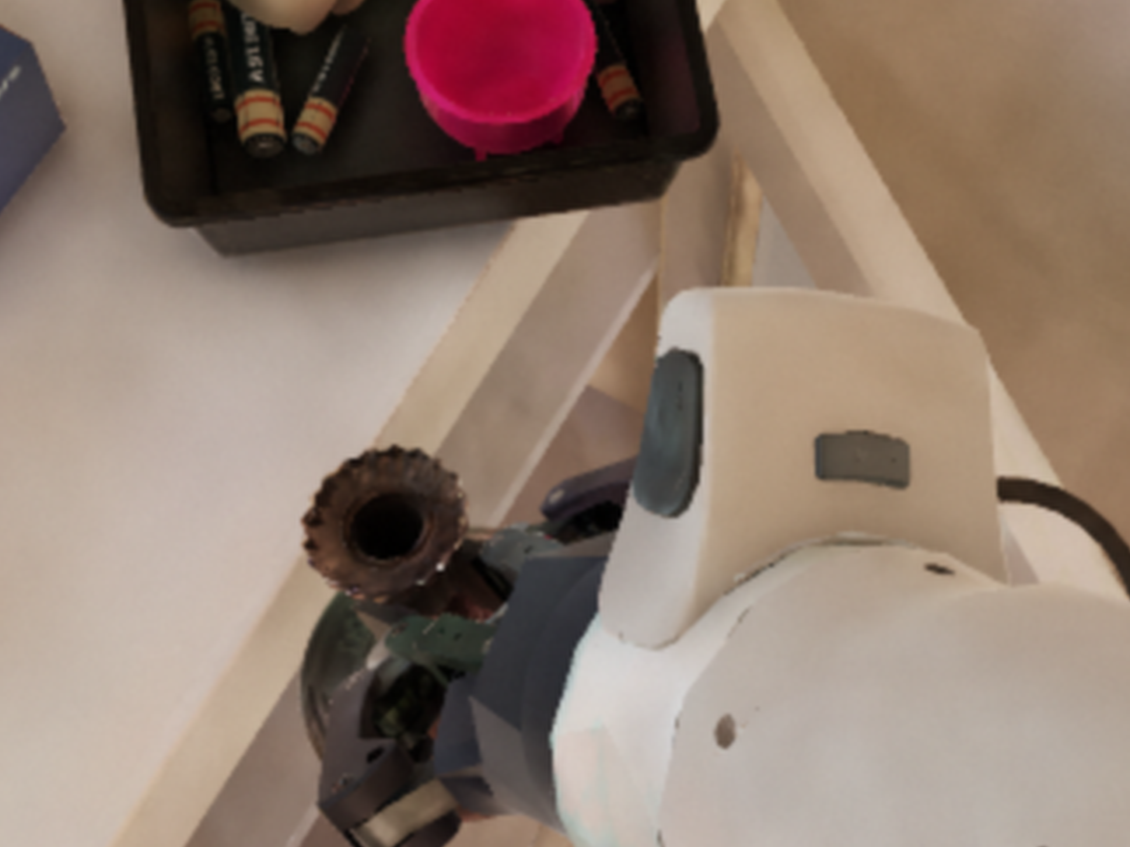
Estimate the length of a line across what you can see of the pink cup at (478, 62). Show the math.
Physical size: about 5.8 cm
Edges: (413, 79), (594, 34)
Apparent size = sqrt((594 - 413)^2 + (79 - 34)^2) = 187 px
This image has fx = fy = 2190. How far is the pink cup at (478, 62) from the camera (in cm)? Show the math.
Distance from the camera = focal length * physical size / apparent size = 2190 * 5.8 / 187 = 67.9 cm
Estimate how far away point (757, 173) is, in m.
0.885
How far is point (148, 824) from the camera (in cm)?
64.4
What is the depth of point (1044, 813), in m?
0.296
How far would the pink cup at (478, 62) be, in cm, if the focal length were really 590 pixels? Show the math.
Distance from the camera = focal length * physical size / apparent size = 590 * 5.8 / 187 = 18.3 cm
